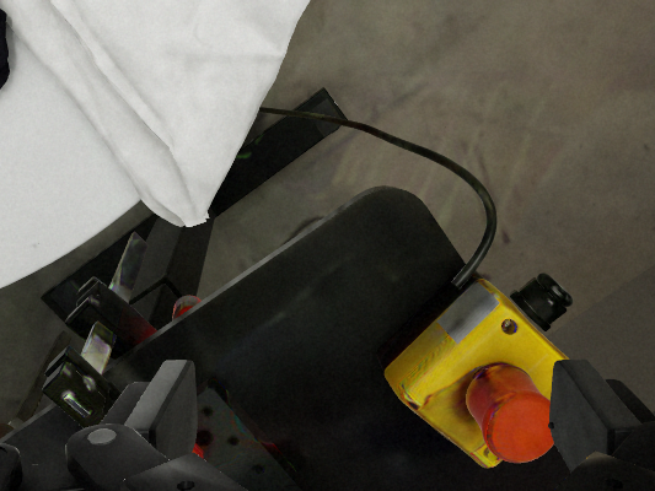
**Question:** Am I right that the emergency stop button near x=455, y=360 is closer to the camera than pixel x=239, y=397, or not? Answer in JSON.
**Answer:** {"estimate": true}

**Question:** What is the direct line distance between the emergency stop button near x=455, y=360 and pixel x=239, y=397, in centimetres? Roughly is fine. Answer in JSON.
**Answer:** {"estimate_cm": 14}

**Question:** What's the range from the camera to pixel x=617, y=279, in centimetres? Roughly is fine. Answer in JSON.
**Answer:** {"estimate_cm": 137}

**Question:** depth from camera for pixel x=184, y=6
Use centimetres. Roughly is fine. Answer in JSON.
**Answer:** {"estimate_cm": 48}

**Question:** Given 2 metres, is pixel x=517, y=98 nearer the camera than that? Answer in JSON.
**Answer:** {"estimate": true}

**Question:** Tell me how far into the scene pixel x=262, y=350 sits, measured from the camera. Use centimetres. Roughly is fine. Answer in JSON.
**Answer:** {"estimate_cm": 44}

